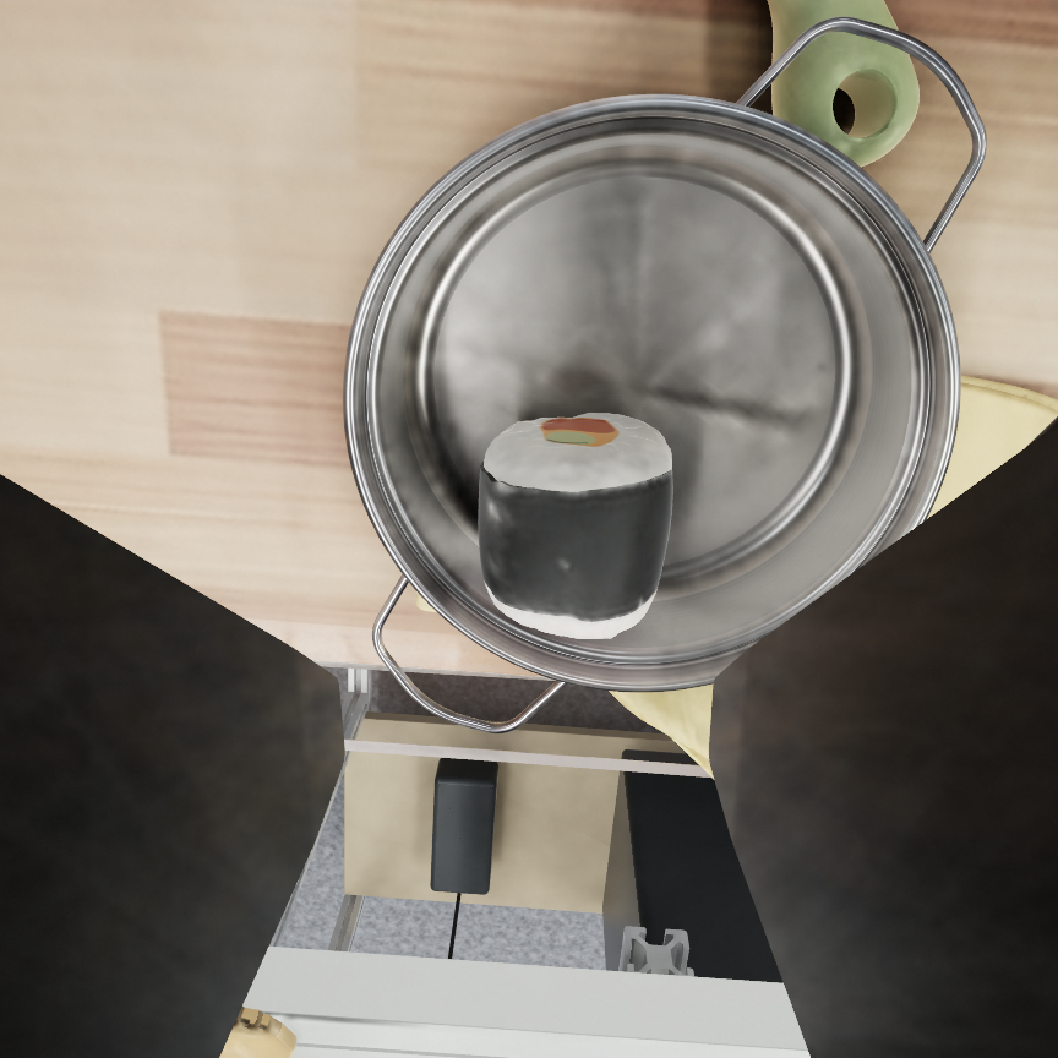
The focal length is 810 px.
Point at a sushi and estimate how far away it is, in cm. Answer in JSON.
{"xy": [611, 517], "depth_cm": 13.0}
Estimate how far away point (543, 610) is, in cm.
13.4
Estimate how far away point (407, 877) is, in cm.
85.3
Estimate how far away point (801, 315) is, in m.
0.150
